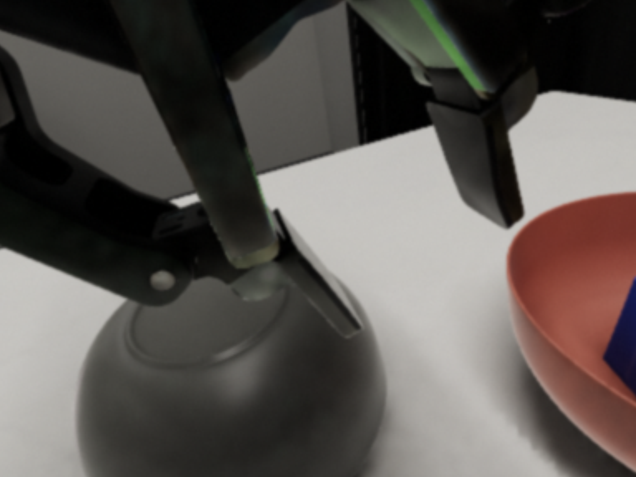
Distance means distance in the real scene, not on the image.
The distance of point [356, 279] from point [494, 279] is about ten centimetres.
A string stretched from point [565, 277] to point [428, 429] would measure thirteen centimetres.
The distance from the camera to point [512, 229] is thirty-two centimetres.
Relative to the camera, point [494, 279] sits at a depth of twenty-seven centimetres.
